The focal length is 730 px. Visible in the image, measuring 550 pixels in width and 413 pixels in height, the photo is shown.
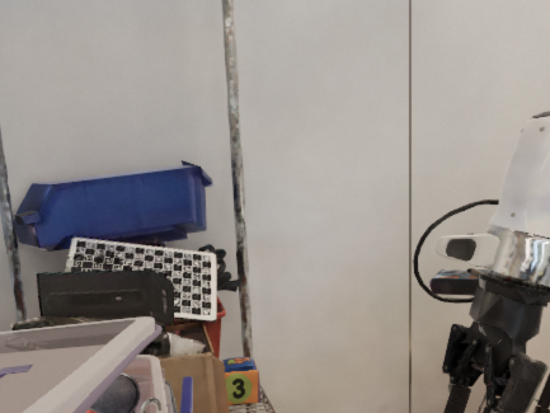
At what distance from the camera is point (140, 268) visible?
1.456m

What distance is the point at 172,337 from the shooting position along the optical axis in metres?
1.235

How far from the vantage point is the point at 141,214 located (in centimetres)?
153.3

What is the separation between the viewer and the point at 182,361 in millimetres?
1203

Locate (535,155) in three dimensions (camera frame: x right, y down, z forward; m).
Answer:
(0.259, -0.047, 0.766)

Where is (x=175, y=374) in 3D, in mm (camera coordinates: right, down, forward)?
(-168, 282, 1199)

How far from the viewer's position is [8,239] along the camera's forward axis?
1523mm

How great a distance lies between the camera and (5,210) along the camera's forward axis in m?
1.517

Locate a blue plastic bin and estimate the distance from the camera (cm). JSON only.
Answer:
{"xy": [158, 209], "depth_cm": 153.9}

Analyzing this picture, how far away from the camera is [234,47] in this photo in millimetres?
1575

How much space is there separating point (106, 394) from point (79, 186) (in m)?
0.830

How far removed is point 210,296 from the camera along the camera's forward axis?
1.432 meters
